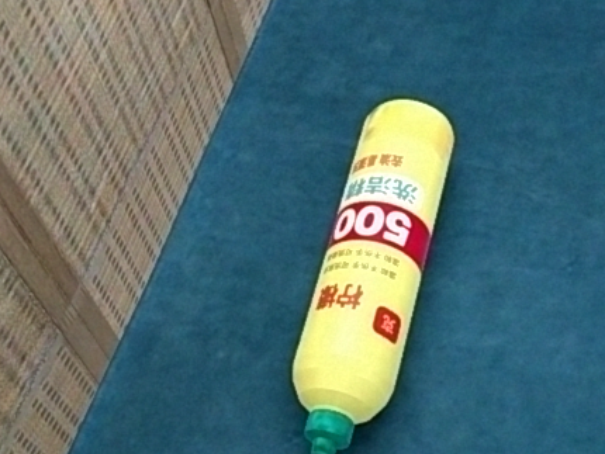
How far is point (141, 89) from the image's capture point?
47.17 inches

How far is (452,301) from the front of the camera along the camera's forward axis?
61.0 cm

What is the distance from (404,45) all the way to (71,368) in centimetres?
60.2

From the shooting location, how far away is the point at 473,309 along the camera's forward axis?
0.604 meters

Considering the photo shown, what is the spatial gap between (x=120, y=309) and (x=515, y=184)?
689 millimetres

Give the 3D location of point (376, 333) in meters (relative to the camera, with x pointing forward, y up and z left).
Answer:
(0.543, -0.060, -0.041)

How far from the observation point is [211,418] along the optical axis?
588 millimetres

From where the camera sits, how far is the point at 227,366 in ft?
1.993

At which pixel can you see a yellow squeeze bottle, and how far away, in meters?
(386,276), 0.563 meters

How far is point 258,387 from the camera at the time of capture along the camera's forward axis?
59.5 cm

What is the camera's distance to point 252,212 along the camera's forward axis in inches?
26.55

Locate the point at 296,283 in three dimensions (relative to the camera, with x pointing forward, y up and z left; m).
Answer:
(0.635, -0.037, 0.004)

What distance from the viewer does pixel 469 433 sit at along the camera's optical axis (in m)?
0.557
